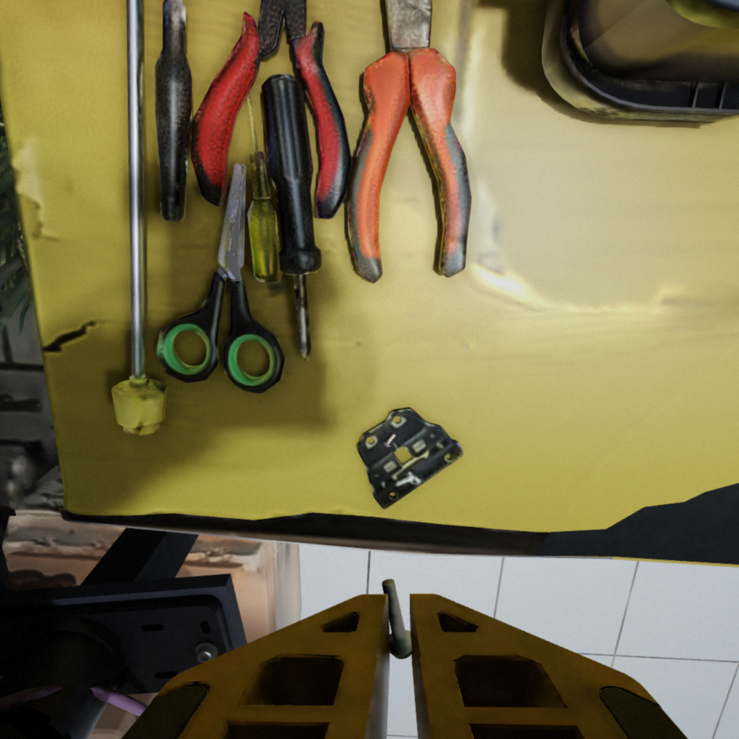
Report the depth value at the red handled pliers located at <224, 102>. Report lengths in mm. 242 mm
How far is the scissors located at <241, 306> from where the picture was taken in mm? 277 mm
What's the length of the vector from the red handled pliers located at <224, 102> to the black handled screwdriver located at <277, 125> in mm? 31 mm
